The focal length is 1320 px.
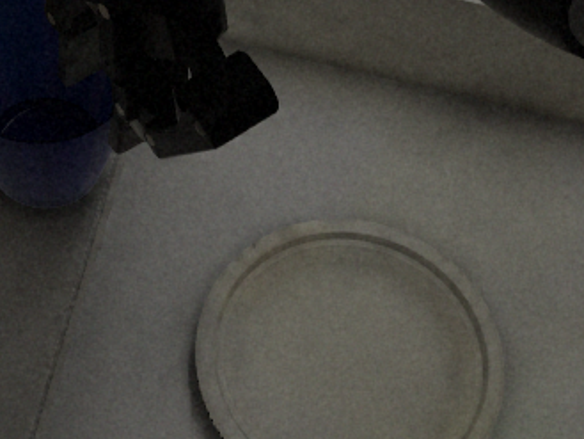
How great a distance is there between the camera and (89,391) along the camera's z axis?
734 mm

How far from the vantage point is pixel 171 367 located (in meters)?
0.75

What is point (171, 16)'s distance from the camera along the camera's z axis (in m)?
0.40

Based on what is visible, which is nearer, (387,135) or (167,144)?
(167,144)

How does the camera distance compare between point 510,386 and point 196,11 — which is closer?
point 196,11

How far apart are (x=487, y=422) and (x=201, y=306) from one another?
6.95 inches

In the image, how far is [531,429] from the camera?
75.7cm

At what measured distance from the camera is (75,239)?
59.8cm

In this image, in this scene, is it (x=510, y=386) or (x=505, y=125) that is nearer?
(x=510, y=386)

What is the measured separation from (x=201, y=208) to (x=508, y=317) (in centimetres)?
19.6

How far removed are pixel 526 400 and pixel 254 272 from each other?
0.17 m

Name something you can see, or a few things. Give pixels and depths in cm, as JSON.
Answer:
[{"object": "plate", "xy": [396, 374], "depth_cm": 76.1}]

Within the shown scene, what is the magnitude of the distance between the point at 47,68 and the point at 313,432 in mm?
263

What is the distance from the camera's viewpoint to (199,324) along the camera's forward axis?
0.74 metres

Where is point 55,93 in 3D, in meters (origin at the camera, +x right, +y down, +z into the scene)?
(-0.109, -0.058, 0.613)

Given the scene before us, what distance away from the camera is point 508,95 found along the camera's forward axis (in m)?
0.85

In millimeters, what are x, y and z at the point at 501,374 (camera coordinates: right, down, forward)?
(120, 88, 752)

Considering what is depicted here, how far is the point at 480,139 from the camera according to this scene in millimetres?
847
